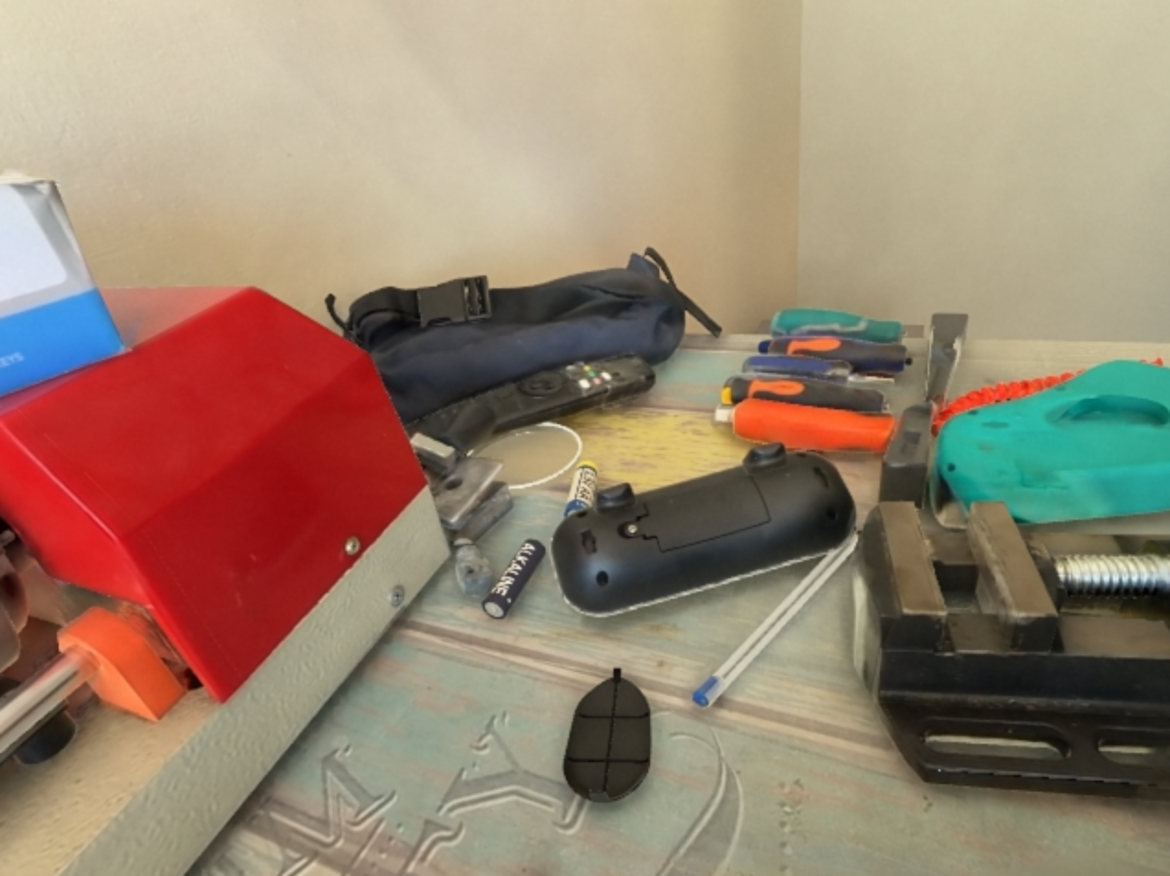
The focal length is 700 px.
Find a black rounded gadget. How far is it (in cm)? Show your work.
Pixel: (717, 550)
Endpoints: (552, 567), (846, 485)
Size in the image = sqrt((846 - 552)^2 + (567 - 485)^2) = 305 px
Actual size ≈ 15.0 cm
Distance = focal length * actual size / size in the image = 700 * 15.0 / 305 = 34.4 cm
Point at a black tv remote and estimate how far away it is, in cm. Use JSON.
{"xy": [612, 379], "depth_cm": 49.6}
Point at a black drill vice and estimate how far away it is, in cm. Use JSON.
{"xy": [1147, 652], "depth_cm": 24.6}
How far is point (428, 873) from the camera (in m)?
0.255
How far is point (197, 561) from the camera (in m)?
0.253
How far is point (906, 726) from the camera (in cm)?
26.5
